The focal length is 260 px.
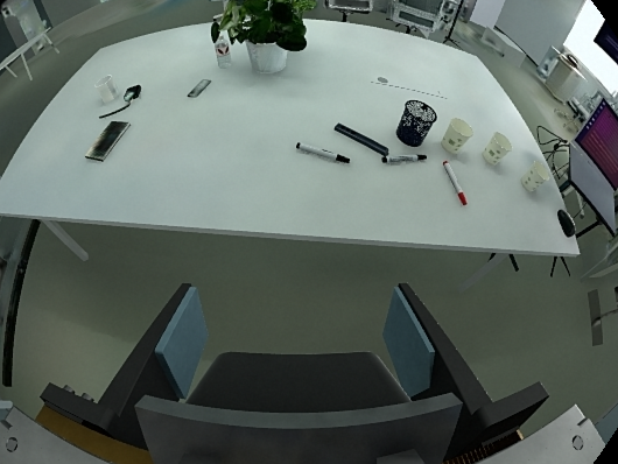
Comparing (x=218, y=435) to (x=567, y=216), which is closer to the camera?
(x=218, y=435)

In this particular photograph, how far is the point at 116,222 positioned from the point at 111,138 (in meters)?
0.321

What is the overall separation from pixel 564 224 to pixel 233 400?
1.037 metres

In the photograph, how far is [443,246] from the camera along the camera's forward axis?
0.542 metres

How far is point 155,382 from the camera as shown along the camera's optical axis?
62 millimetres

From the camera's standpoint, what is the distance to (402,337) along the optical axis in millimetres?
92

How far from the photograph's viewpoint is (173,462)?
1.4 cm

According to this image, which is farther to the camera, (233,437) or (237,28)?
(237,28)

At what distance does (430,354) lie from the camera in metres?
0.070

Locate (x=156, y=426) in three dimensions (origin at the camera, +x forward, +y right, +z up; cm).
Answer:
(1.4, -1.2, -1.6)

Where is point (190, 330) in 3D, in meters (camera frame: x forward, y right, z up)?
(0.090, -0.046, -0.039)

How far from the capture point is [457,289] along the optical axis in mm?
1242

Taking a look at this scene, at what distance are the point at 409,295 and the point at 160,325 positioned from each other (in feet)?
0.308

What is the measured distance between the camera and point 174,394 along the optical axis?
2.86 inches

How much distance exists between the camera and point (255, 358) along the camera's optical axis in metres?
0.030

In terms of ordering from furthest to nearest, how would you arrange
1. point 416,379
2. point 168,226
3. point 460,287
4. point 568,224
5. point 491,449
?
point 460,287 → point 568,224 → point 168,226 → point 416,379 → point 491,449

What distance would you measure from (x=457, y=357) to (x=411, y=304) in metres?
0.030
